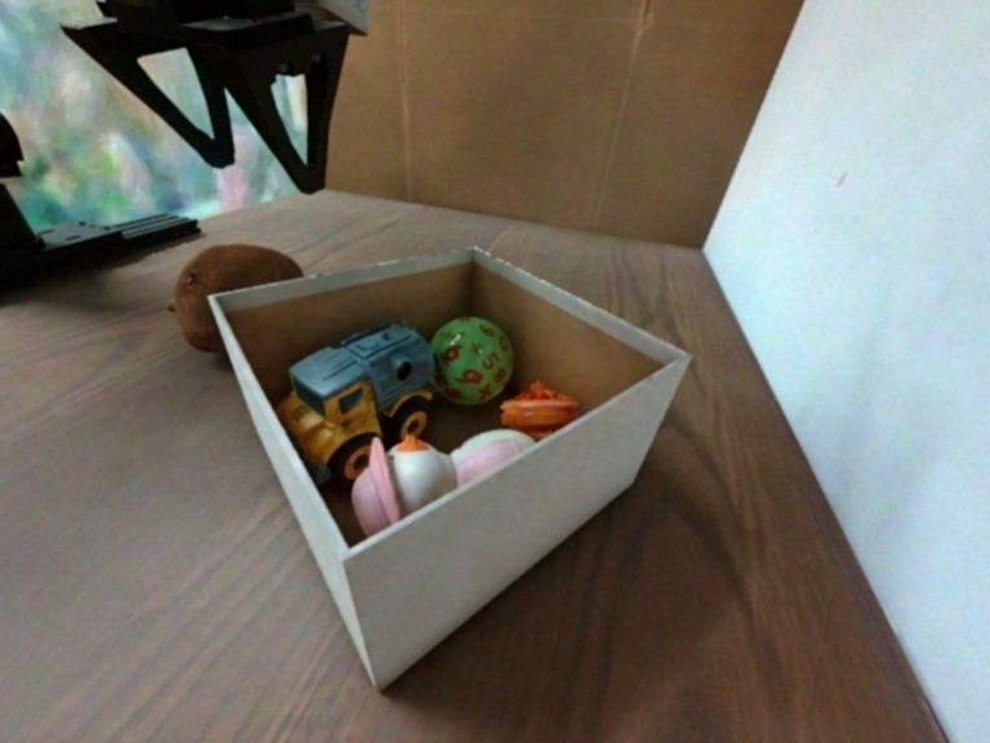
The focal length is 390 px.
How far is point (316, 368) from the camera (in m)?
0.219
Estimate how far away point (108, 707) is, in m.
0.150
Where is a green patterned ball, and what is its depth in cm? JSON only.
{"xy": [480, 347], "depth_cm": 26.7}
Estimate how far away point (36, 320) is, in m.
0.357
